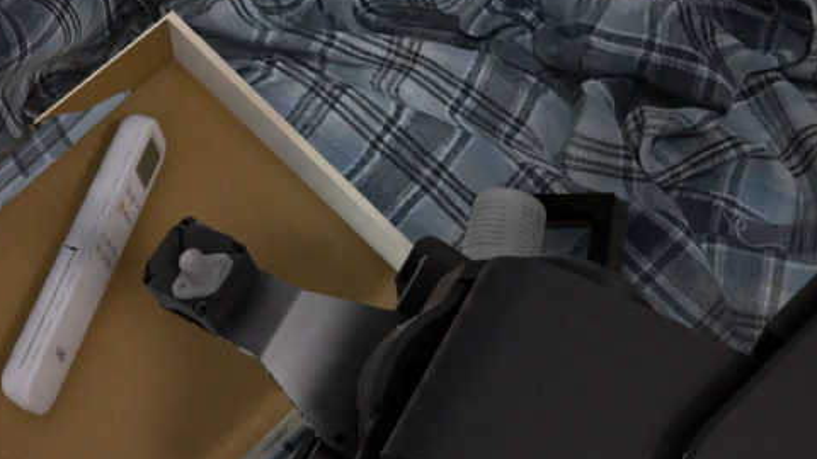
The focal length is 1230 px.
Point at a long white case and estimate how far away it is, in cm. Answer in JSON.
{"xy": [96, 225], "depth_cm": 55.5}
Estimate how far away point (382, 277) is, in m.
0.58
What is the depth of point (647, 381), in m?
0.28
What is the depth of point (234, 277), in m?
0.38
